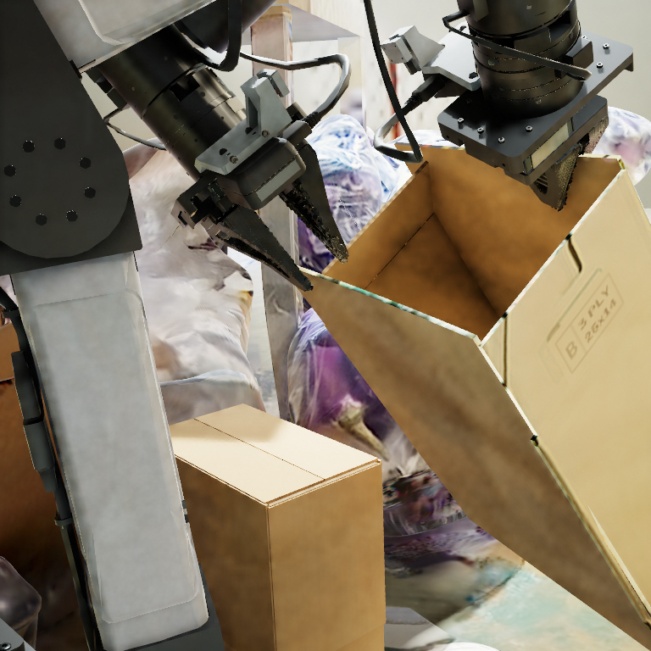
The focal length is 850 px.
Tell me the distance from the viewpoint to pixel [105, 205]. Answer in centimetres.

35.7cm

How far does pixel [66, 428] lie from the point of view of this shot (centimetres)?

39.5cm

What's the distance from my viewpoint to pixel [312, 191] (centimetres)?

55.5cm

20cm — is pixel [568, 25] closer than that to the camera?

no

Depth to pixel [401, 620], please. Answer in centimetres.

104.6cm

